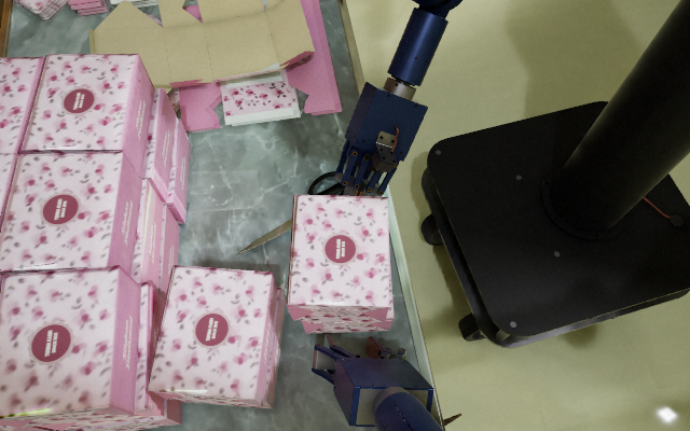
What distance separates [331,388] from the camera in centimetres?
73.0

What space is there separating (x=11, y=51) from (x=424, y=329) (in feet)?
3.664

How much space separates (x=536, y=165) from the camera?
1.277m

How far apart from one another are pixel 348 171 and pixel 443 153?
586 mm

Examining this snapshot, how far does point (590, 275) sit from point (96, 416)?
3.186 feet

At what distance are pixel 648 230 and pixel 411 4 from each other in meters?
1.209

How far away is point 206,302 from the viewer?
2.072 ft

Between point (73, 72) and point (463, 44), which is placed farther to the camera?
point (463, 44)

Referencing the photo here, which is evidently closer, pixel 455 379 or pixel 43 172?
pixel 43 172

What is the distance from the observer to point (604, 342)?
148.1 centimetres

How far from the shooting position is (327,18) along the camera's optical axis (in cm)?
102.0

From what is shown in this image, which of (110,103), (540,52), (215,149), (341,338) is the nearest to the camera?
(110,103)

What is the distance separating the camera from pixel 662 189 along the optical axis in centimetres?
125.4

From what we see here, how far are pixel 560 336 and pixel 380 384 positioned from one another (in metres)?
1.098

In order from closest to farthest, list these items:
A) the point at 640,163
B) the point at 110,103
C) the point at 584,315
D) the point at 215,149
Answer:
1. the point at 110,103
2. the point at 215,149
3. the point at 640,163
4. the point at 584,315

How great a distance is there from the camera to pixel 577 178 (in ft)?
3.599

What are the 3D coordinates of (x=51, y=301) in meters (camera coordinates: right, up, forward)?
(-0.293, -0.086, 0.556)

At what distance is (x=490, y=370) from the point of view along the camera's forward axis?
4.737ft

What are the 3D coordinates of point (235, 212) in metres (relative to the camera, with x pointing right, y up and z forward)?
(-0.165, 0.004, 0.842)

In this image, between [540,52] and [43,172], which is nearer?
[43,172]

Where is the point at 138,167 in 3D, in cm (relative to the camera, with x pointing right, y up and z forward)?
(-25.5, 5.9, 69.0)

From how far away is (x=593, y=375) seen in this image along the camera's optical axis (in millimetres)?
1442

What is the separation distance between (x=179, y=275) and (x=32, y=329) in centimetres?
15.8
